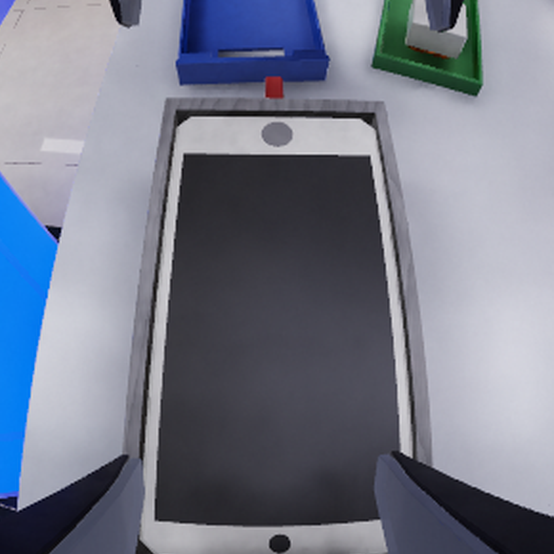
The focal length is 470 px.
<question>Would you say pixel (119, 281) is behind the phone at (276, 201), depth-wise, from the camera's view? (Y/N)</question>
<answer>Y.</answer>
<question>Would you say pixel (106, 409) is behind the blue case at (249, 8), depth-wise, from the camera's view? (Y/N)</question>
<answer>N.</answer>
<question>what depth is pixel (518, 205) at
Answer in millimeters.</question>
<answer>Approx. 172 mm.</answer>
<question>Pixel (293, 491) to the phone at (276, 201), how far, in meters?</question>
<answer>Approx. 0.070 m.</answer>
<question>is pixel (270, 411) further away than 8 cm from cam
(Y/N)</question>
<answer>Y.</answer>
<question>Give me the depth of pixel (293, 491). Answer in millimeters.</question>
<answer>Approx. 95 mm.</answer>
